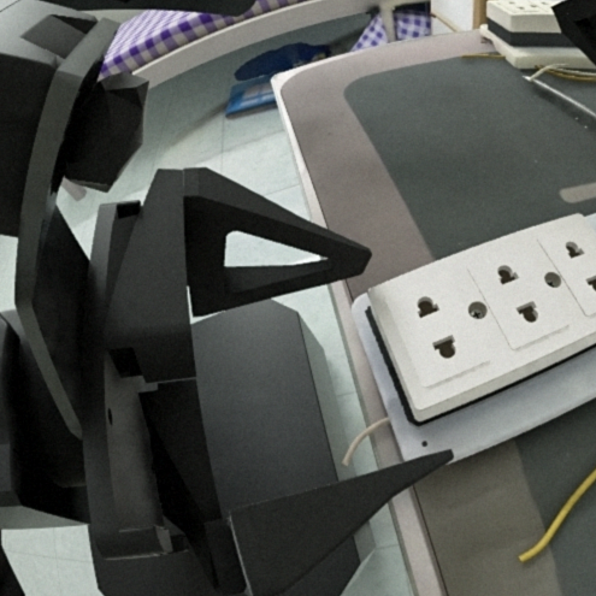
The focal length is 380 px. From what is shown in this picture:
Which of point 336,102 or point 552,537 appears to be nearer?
point 552,537

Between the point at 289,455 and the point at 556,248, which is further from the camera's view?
the point at 289,455

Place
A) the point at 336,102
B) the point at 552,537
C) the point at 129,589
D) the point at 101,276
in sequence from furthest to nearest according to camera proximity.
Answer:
1. the point at 129,589
2. the point at 336,102
3. the point at 552,537
4. the point at 101,276

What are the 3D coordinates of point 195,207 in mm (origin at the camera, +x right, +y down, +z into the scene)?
(-33, -29, 119)

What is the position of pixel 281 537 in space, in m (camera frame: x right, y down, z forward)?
(-0.005, 0.047, 0.065)

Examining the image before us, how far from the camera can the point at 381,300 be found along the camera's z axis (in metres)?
0.16

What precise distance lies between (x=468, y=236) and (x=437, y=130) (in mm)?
109

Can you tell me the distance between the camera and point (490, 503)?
0.469 ft

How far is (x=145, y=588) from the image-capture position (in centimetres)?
57.6

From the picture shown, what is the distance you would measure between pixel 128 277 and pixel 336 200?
0.618 ft

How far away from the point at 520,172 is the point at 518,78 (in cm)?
14.2

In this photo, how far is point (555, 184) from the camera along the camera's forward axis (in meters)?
0.21

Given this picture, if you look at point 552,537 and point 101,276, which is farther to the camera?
point 552,537

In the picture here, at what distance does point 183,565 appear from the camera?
0.58 m

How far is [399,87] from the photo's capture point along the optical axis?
0.31m

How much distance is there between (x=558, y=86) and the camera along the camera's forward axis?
10.43 inches

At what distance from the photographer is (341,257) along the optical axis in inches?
6.00

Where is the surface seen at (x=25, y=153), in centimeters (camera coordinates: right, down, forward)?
(-3.2, -1.8, 3.5)

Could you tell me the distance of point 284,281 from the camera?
0.522 ft

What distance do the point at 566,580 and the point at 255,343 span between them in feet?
2.23

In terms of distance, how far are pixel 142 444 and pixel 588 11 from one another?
0.902ft

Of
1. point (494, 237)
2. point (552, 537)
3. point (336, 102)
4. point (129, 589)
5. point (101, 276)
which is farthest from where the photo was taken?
point (129, 589)

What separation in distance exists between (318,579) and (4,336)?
63.0 cm
